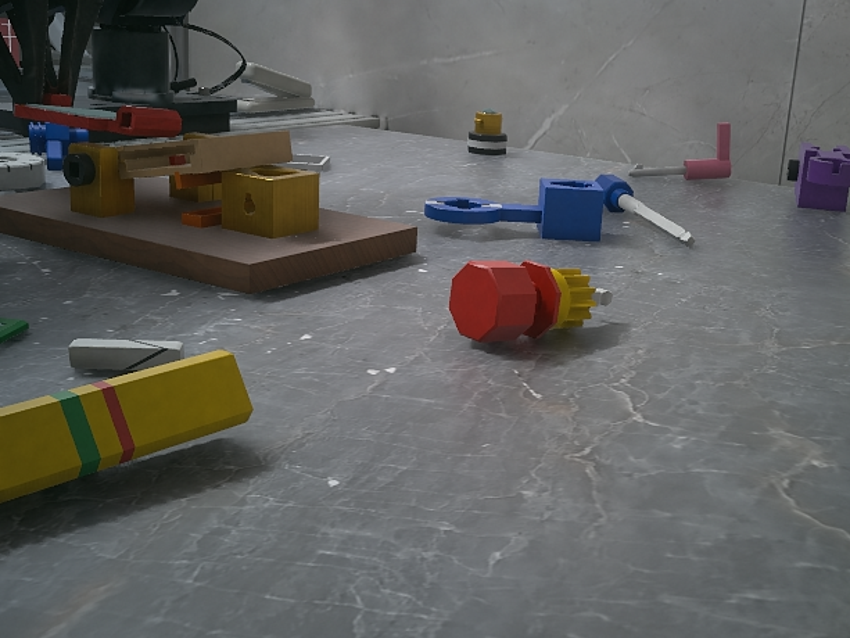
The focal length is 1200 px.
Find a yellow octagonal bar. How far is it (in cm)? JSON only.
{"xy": [89, 418], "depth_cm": 33.9}
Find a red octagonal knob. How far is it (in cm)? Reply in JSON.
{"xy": [473, 307], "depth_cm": 50.0}
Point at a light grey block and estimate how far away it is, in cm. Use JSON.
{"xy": [136, 359], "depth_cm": 44.3}
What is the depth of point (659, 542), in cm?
33.7
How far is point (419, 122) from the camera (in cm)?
128.4
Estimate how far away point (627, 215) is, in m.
0.832
